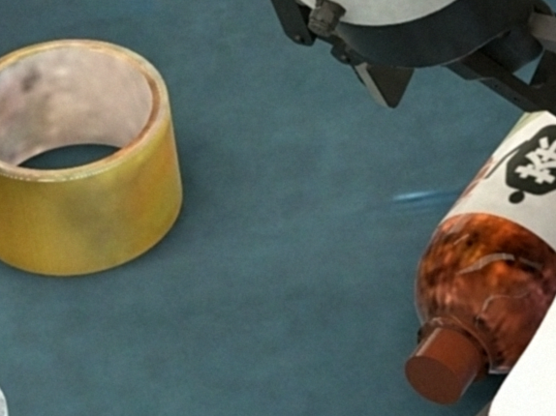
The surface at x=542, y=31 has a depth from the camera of one hundred twenty-five centimetres.
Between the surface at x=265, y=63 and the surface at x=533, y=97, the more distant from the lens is the surface at x=265, y=63.
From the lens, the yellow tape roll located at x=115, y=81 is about one hundred fifty-one centimetres away.
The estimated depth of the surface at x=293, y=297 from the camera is one hundred forty-six centimetres.
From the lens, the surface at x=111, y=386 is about one hundred forty-three centimetres away.
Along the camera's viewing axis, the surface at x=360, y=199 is one hundred fifty centimetres out.
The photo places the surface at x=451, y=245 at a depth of one hundred thirty-eight centimetres.
